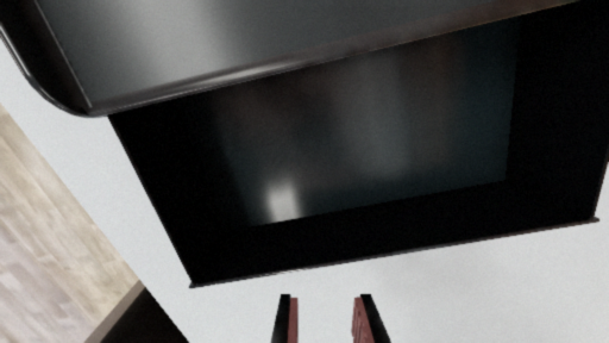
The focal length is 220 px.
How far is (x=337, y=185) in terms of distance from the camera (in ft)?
0.582

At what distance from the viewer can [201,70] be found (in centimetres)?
9.1

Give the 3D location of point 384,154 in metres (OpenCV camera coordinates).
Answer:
(0.060, -0.013, 0.168)

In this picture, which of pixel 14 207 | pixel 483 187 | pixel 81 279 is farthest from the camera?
pixel 81 279

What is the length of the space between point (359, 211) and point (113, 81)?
16.4 cm

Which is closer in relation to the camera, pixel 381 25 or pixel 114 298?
pixel 381 25

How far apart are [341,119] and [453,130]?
0.267 feet

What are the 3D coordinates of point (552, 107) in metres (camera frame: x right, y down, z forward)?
(0.144, -0.037, 0.130)

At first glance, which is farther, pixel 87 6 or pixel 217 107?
pixel 217 107

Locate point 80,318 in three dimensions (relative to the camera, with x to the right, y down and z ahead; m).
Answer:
(-1.318, 0.863, 1.318)

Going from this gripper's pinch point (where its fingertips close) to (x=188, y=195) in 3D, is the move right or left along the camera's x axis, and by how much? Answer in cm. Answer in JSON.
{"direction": "left", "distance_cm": 8.8}

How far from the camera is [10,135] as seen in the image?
94.2 cm

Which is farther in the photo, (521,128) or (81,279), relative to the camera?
(81,279)

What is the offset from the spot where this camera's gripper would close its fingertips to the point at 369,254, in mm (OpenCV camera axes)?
(30, -12, 40)

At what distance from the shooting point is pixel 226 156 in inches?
6.71

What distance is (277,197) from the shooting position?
18.2 centimetres

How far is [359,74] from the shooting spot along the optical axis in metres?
0.150

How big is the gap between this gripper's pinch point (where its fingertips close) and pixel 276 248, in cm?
7.0

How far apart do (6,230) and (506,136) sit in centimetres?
190.2

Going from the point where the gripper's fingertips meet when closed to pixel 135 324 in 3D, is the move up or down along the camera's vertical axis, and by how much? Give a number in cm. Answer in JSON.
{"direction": "down", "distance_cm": 15.1}

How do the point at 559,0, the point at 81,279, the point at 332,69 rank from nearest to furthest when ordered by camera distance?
the point at 559,0, the point at 332,69, the point at 81,279

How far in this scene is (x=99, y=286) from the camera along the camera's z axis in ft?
4.034

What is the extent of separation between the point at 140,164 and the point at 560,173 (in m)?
0.239

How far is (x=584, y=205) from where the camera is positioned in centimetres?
12.4

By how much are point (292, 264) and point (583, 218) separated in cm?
16.7

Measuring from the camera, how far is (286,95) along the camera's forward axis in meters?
0.155

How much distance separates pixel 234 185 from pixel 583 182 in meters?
0.215
